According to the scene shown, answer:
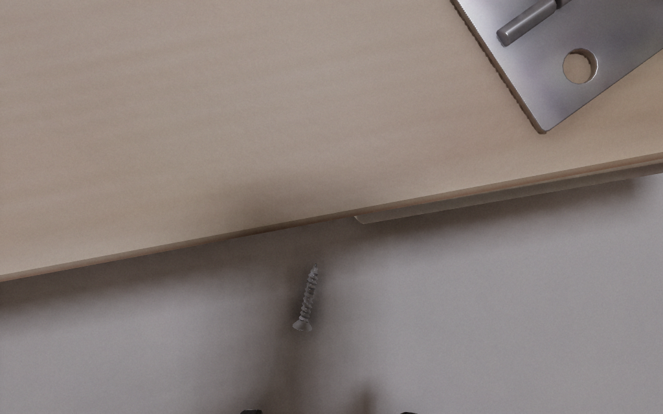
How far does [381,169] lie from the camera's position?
0.061m

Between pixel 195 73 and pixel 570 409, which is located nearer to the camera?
pixel 195 73

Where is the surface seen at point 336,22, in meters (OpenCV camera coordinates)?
(0.001, -0.030, 0.060)

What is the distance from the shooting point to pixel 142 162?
61 millimetres

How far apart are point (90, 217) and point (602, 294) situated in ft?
0.494

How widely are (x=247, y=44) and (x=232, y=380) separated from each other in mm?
111

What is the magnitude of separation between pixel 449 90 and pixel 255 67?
1.27 inches

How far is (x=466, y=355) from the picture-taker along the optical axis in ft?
0.414

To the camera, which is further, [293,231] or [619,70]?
[293,231]

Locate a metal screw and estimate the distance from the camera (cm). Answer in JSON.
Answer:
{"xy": [307, 298], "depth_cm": 12.1}

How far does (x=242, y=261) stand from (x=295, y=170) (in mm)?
72

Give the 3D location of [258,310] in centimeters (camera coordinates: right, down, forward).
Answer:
(-2.5, 3.6, 12.5)

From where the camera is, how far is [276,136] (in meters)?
0.061

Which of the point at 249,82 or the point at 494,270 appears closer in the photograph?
the point at 249,82

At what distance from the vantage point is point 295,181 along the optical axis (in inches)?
2.41

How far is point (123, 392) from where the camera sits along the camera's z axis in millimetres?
126

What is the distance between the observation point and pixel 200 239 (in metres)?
0.062

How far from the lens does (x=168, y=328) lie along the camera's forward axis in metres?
0.126
